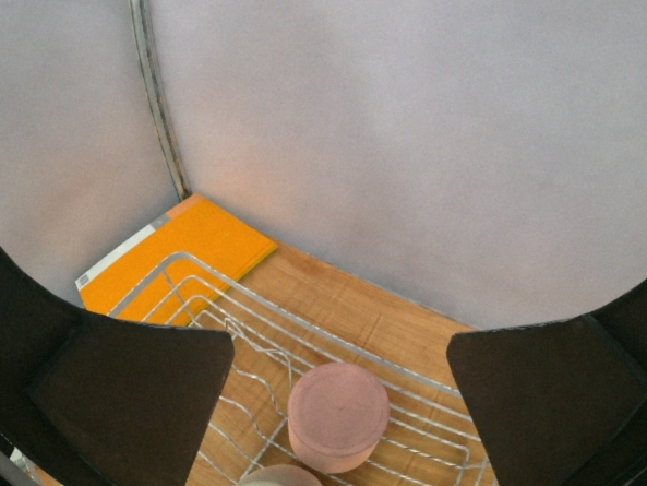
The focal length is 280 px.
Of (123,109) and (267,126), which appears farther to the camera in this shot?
(123,109)

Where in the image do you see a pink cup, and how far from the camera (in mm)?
(356, 417), 143 mm

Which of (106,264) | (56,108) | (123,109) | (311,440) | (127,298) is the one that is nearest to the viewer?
(311,440)

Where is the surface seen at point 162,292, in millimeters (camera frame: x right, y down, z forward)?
(-249, 75, 386)

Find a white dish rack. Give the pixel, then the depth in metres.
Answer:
(155,270), 0.276 metres

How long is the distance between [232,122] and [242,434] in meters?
0.41

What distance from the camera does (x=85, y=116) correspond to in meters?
0.32

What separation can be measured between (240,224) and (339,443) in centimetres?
41.5

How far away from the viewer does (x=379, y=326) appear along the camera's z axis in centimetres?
35.7

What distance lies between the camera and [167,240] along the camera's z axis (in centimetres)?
46.2

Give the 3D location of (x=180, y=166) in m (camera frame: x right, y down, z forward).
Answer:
(-0.293, -0.156, 0.518)

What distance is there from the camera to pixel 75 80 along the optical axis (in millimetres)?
278

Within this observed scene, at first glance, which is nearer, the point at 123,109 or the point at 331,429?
the point at 331,429

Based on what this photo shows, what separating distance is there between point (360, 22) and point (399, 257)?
28.6 cm

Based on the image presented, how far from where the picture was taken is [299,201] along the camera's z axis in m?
0.41

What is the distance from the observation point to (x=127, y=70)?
352mm

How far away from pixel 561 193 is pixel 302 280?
0.35 meters

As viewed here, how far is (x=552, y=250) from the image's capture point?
23.6cm

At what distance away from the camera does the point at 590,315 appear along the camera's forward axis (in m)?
0.04
